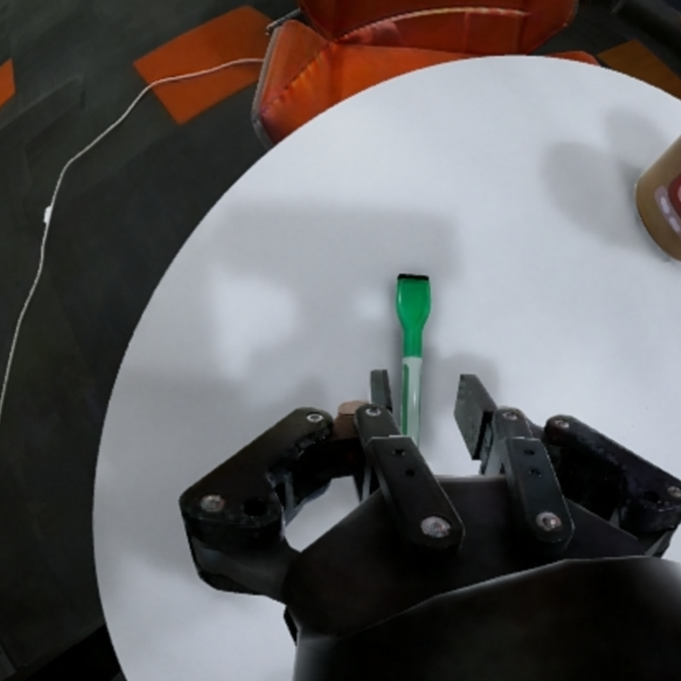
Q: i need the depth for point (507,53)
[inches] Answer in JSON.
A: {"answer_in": 25.5}
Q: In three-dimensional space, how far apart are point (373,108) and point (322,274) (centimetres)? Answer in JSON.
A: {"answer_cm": 14.3}
